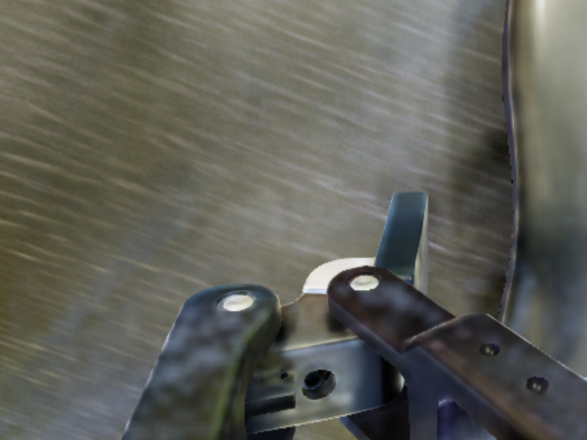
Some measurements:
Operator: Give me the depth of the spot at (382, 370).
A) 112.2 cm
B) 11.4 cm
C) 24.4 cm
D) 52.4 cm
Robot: B) 11.4 cm
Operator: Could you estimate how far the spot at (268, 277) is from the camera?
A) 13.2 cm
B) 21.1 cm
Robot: B) 21.1 cm
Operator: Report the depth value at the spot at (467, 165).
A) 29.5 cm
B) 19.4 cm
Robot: B) 19.4 cm
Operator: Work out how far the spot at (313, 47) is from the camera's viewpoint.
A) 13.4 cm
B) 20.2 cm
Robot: B) 20.2 cm
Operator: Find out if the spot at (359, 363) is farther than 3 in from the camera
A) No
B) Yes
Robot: B) Yes
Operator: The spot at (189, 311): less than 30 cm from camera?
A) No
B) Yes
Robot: B) Yes
